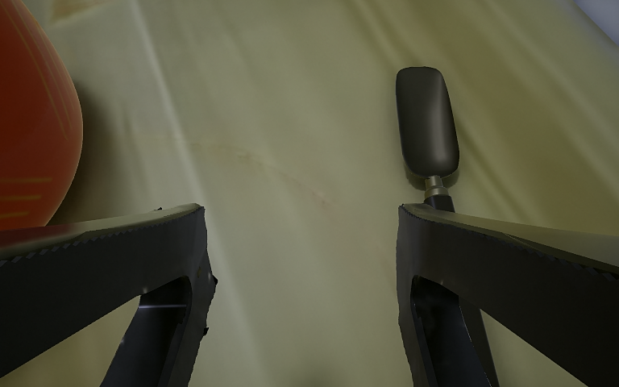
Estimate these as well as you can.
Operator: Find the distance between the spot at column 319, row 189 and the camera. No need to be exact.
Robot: The spot at column 319, row 189 appears at a camera distance of 16 cm.
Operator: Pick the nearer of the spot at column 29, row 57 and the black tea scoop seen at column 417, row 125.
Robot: The spot at column 29, row 57 and the black tea scoop seen at column 417, row 125 differ in depth, and the closer of them is the spot at column 29, row 57.
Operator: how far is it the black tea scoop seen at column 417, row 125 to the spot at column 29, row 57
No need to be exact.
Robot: Going straight from the black tea scoop seen at column 417, row 125 to the spot at column 29, row 57 covers 13 cm.
